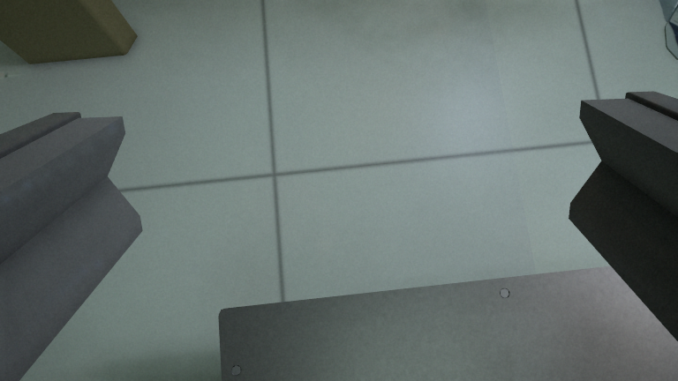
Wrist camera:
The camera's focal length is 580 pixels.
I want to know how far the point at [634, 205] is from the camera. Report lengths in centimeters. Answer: 8.4 centimeters
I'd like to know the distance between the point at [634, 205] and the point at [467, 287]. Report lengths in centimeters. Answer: 49.9 centimeters
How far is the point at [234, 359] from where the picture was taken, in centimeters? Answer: 56.0 centimeters
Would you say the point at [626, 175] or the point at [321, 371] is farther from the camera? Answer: the point at [321, 371]
